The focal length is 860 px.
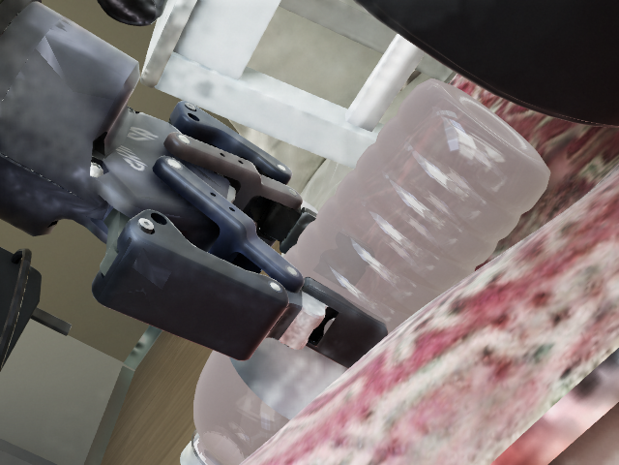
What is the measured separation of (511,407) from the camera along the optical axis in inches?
6.87

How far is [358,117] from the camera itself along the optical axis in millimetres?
618

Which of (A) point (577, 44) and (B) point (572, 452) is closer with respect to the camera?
(B) point (572, 452)

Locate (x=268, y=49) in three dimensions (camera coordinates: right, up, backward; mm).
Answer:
(-48, 212, -1003)

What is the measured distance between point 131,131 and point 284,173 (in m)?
0.077

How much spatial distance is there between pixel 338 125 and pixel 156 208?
1.105 ft

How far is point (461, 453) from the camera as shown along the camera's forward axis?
0.179 m

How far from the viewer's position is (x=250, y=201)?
1.201ft

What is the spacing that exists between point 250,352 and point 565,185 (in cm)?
14.3

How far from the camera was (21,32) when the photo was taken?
28.3 centimetres

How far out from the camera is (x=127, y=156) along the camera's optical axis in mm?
306

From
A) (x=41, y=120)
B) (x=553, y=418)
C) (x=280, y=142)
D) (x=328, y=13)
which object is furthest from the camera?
(x=280, y=142)

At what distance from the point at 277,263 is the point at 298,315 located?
2.0 cm

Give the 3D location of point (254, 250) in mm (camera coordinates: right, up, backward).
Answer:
(-19, -6, -299)

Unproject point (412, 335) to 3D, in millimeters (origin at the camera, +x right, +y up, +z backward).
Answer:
(26, -26, -219)

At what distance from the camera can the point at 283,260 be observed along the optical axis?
0.305 meters

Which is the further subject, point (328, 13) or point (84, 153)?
point (328, 13)

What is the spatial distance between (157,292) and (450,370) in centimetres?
10.7

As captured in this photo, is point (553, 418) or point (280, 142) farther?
point (280, 142)

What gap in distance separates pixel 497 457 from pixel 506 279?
0.154 feet

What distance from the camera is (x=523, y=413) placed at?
0.170m

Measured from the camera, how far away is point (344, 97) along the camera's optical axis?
935 mm

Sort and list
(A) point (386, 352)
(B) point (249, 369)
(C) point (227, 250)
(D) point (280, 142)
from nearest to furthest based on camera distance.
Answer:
(A) point (386, 352)
(C) point (227, 250)
(B) point (249, 369)
(D) point (280, 142)
